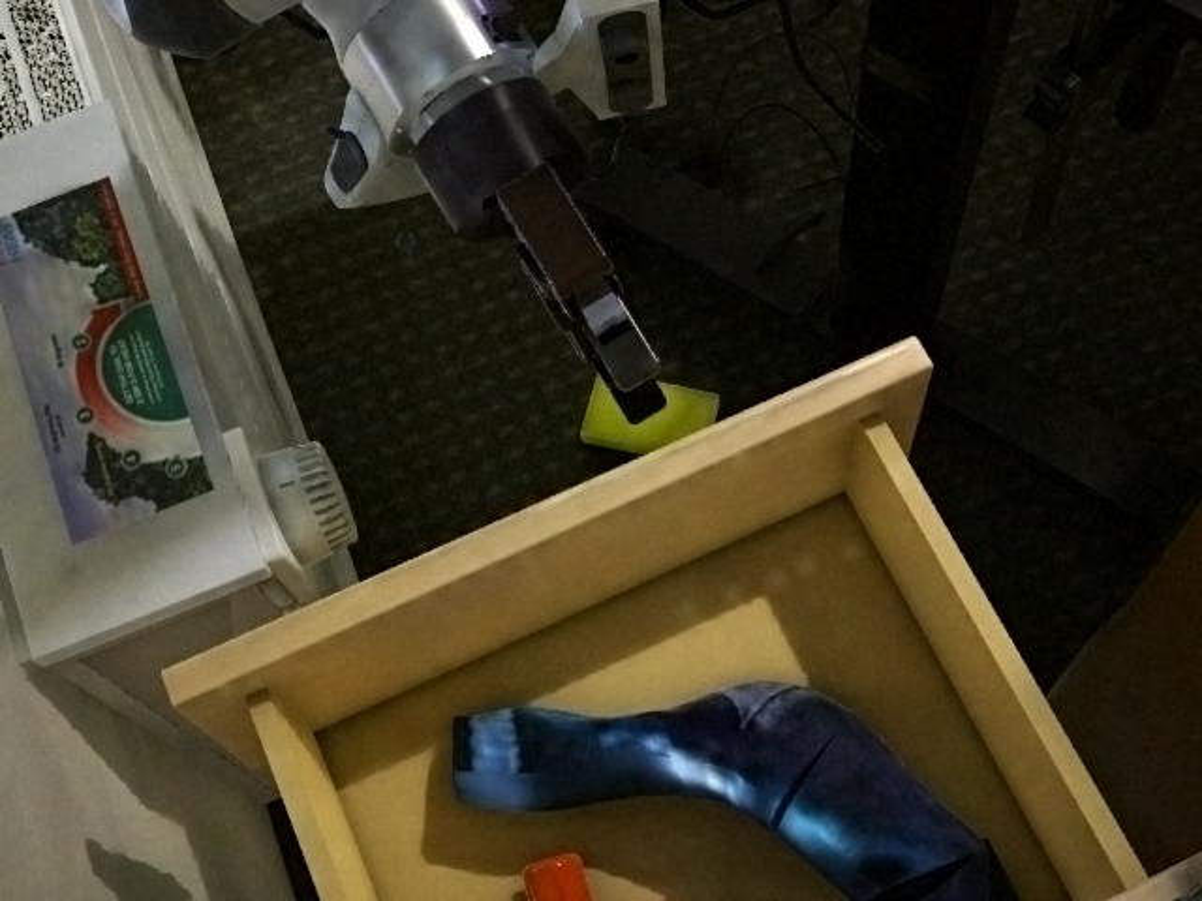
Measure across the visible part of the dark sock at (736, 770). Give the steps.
True size: about 23.6 cm
Edge pixels: (494, 711), (970, 828)
Size in the image = sqrt((970 - 494)^2 + (828 - 711)^2) = 490 px
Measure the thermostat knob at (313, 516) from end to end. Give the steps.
True size: about 6.1 cm
Edge pixels: (286, 449), (329, 555)
Size in the image = sqrt((329 - 286)^2 + (555 - 449)^2) = 114 px
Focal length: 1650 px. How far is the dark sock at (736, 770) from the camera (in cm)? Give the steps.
Depth = focal length * true size / size in the image = 1650 * 23.6 / 490 = 79.5 cm
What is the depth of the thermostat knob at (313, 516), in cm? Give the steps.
Depth = focal length * true size / size in the image = 1650 * 6.1 / 114 = 88.3 cm
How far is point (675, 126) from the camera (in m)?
1.629
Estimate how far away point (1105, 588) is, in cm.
142.4
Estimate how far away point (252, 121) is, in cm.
166.6
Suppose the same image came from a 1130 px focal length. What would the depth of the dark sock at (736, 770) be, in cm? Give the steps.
Depth = focal length * true size / size in the image = 1130 * 23.6 / 490 = 54.4 cm
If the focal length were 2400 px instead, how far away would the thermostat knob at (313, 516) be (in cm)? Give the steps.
Depth = focal length * true size / size in the image = 2400 * 6.1 / 114 = 128.4 cm
